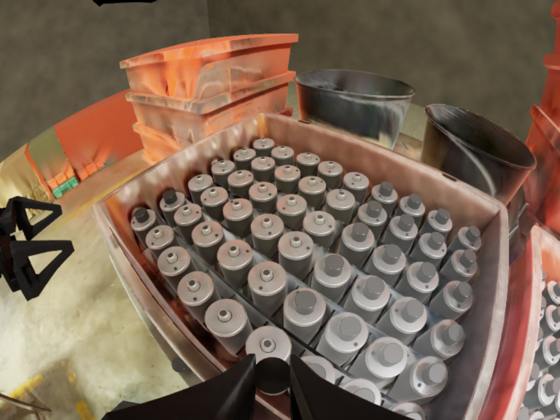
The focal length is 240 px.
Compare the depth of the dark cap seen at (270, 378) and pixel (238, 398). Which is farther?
the dark cap seen at (270, 378)
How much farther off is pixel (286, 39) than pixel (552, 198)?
~287mm
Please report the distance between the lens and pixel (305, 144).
~359mm
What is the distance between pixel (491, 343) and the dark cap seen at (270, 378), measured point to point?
~155mm
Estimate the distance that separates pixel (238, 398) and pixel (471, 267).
~250mm
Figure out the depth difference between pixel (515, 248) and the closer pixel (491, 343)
~125mm
